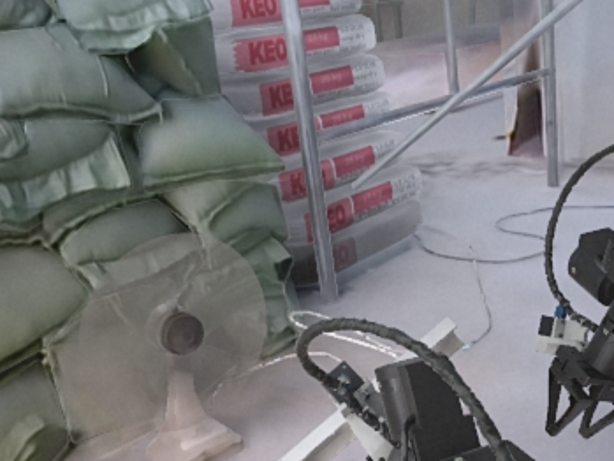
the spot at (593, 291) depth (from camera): 86cm
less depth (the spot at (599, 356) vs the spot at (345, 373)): the spot at (345, 373)
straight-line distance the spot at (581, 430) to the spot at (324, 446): 31cm
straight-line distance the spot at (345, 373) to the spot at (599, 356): 30cm
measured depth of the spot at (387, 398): 62cm
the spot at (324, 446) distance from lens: 85cm
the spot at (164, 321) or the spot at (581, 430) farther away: the spot at (164, 321)
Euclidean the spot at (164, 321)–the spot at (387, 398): 69cm
